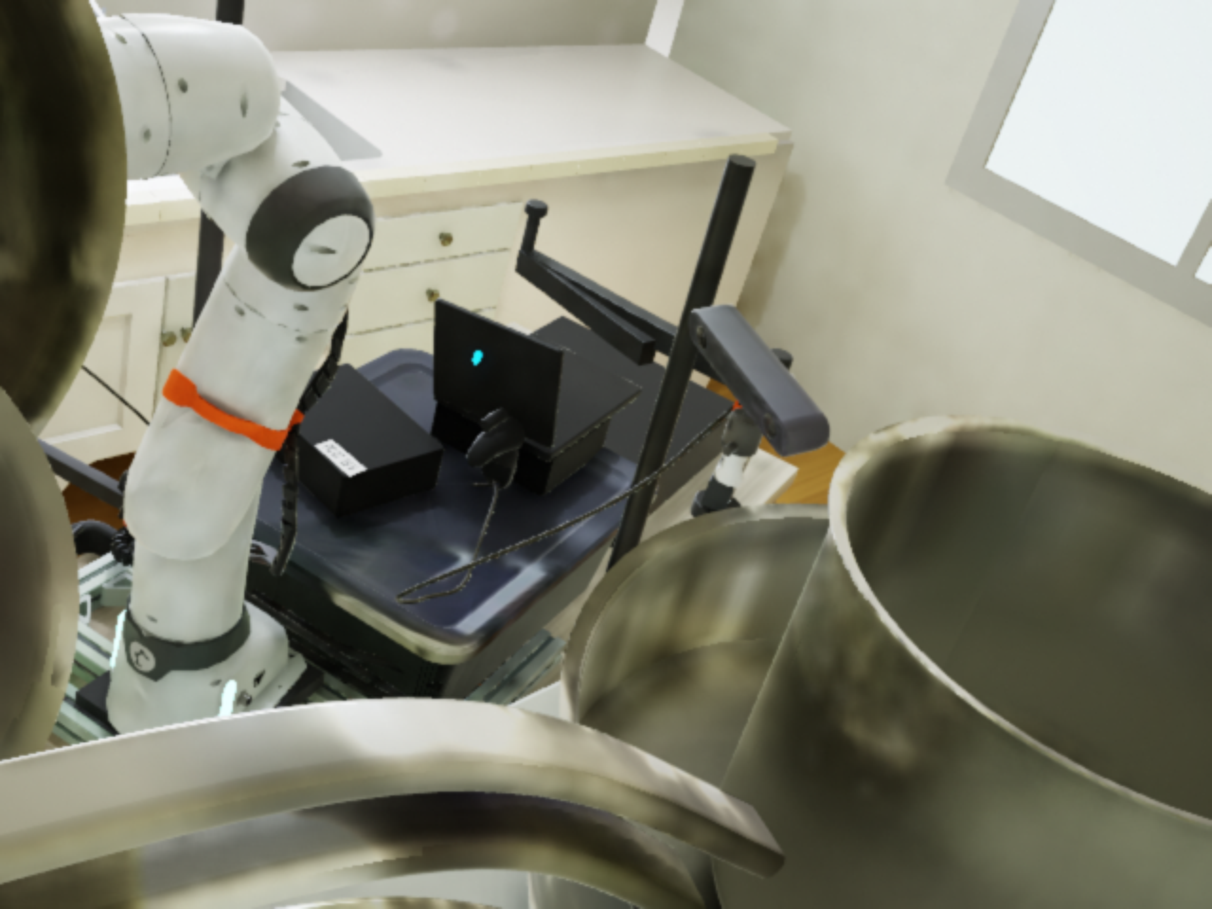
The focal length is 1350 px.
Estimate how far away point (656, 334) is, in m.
1.294
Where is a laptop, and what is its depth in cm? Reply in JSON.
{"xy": [499, 362], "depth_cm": 163.1}
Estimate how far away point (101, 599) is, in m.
1.612
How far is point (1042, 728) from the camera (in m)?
0.502
